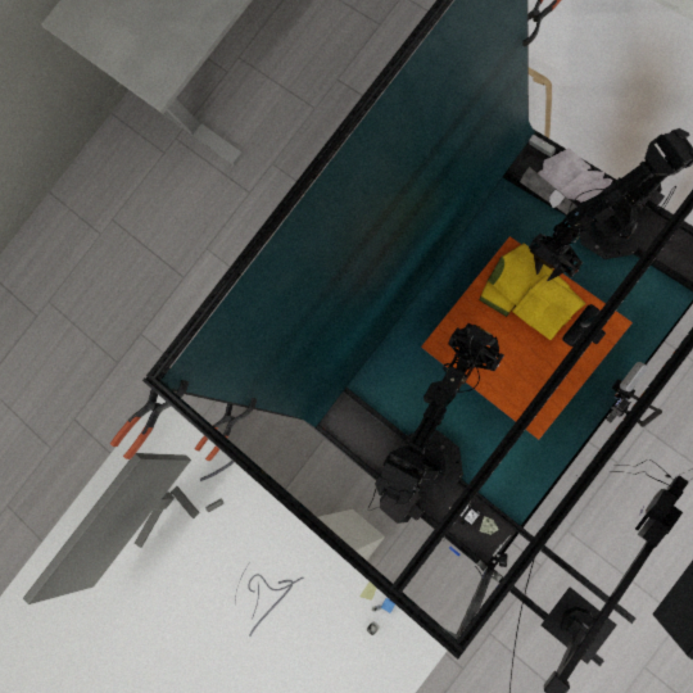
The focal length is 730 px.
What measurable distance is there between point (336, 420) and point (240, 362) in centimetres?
74.4

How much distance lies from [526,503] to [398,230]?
910 mm

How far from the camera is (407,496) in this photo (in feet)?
5.97

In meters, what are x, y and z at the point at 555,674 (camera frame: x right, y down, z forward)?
(0.517, 0.813, 1.821)

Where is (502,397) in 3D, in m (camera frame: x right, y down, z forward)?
(0.463, 0.151, 2.167)

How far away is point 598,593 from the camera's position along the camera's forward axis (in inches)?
82.70

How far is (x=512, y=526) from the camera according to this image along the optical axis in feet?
7.16

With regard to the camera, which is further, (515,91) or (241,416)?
(515,91)

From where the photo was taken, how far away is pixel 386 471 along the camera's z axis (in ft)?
6.03

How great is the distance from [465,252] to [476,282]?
0.17 metres

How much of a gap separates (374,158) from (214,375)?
59.2cm

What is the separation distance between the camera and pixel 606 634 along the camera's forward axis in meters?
2.07

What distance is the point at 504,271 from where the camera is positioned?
2.21 metres

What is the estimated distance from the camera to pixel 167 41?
9.187 ft

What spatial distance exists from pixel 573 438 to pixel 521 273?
52.0 centimetres

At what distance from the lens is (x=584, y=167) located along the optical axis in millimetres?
2259

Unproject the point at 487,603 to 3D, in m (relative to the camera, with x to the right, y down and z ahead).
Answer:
(0.233, 0.427, 1.219)

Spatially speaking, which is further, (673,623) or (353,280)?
(353,280)

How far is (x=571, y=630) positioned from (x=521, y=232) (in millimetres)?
1191

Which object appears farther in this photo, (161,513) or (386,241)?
(161,513)

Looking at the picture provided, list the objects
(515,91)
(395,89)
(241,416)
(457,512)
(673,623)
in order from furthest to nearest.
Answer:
(515,91) → (241,416) → (673,623) → (395,89) → (457,512)

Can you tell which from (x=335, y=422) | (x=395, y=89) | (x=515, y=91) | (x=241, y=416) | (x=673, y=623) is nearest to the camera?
(x=395, y=89)

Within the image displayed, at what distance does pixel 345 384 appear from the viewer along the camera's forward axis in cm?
237.0
